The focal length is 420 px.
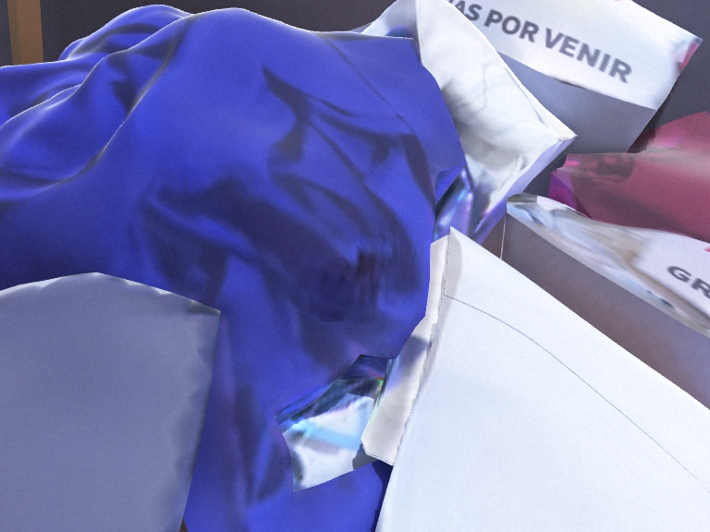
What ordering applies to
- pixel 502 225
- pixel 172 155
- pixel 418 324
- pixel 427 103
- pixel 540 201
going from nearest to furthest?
pixel 172 155 → pixel 418 324 → pixel 427 103 → pixel 540 201 → pixel 502 225

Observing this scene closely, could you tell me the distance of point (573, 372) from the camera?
0.16 m

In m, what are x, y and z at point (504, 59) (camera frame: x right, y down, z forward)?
(0.104, -0.144, 0.290)

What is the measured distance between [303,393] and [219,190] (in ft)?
0.26

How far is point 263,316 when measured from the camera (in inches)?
5.98

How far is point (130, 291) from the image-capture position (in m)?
0.13

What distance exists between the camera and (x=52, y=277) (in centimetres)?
14.7

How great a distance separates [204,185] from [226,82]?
53mm

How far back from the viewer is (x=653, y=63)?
0.928ft

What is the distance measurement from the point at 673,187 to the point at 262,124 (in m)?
0.26

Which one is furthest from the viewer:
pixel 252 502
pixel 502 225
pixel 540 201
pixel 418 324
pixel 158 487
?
pixel 502 225

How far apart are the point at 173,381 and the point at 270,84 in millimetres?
137

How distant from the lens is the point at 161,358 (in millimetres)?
116

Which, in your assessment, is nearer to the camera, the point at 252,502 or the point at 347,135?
the point at 252,502

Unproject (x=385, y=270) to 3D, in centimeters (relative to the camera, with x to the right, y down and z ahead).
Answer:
(1.3, 0.2, 17.6)

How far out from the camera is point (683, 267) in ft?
0.73

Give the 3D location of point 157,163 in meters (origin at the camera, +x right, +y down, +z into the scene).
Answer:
(-0.071, -0.037, 0.150)

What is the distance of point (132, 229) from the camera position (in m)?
0.15

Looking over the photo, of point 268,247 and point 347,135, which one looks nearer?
point 268,247

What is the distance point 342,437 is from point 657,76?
313 mm

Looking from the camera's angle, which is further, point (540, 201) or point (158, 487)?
point (540, 201)

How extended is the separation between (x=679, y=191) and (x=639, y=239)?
0.202 feet

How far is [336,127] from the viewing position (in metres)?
0.19
